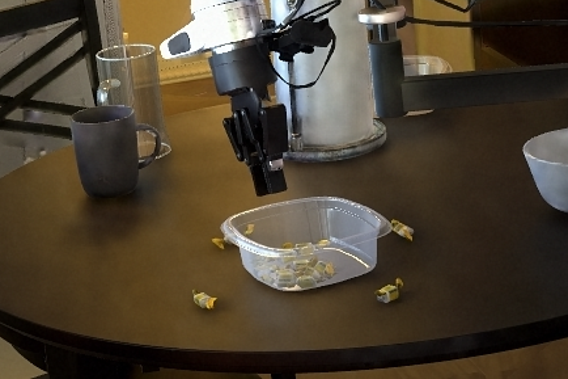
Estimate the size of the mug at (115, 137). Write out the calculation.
Actual size ≈ 12.8 cm
Opposite edges: (110, 105), (125, 193)
Size in the image = √((125 − 110)² + (193 − 105)²) = 89 px
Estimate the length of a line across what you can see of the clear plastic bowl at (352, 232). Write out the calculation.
Actual size ≈ 17.6 cm
Opposite edges: (240, 256), (392, 226)
Size in the image = √((392 − 240)² + (256 − 226)²) = 155 px
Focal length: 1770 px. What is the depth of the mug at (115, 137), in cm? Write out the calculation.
Distance from the camera = focal length × actual size ÷ size in the image = 1770 × 12.8 ÷ 89 = 254.6 cm
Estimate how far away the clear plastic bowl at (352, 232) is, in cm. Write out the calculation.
Distance from the camera = focal length × actual size ÷ size in the image = 1770 × 17.6 ÷ 155 = 201.0 cm
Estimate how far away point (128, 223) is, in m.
2.276
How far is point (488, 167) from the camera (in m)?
2.326
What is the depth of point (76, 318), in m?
1.973
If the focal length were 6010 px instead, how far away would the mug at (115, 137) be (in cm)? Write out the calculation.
Distance from the camera = focal length × actual size ÷ size in the image = 6010 × 12.8 ÷ 89 = 864.4 cm
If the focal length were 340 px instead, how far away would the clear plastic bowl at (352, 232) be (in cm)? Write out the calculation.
Distance from the camera = focal length × actual size ÷ size in the image = 340 × 17.6 ÷ 155 = 38.6 cm
